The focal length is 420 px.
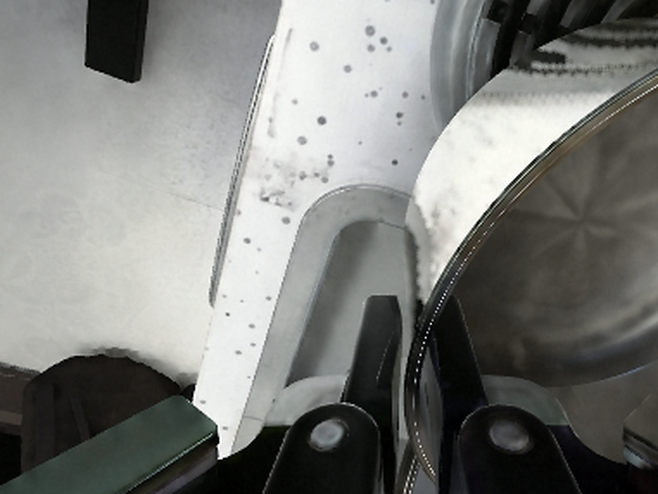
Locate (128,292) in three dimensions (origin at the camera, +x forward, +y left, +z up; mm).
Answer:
(971, 399, -91)

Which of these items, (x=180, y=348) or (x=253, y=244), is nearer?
(x=253, y=244)

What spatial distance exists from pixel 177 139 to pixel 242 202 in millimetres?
662

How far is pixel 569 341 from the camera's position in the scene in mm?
147

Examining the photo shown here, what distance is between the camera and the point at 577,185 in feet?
0.377

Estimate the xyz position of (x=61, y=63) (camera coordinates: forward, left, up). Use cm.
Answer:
(73.0, 40.3, 28.9)

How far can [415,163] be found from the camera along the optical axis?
0.498 feet

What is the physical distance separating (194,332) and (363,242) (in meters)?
0.844

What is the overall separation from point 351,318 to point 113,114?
660 mm

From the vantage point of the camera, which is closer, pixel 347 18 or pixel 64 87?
pixel 347 18

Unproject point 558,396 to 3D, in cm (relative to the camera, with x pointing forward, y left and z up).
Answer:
(13.6, -8.1, -5.2)

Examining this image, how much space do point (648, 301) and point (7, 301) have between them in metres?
1.169

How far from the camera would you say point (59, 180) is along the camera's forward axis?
845mm

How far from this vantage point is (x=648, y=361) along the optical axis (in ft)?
0.436

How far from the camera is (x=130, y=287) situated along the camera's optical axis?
0.963 m

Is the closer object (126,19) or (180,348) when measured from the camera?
(126,19)

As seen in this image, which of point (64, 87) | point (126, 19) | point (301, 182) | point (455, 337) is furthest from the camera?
point (64, 87)

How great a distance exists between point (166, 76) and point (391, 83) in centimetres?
67.5

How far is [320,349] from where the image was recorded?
0.986ft

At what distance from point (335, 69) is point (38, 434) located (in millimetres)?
956

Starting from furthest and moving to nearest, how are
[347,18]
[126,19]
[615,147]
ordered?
[126,19] > [347,18] > [615,147]

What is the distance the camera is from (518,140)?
0.063 m

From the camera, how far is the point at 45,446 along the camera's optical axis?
2.792 feet
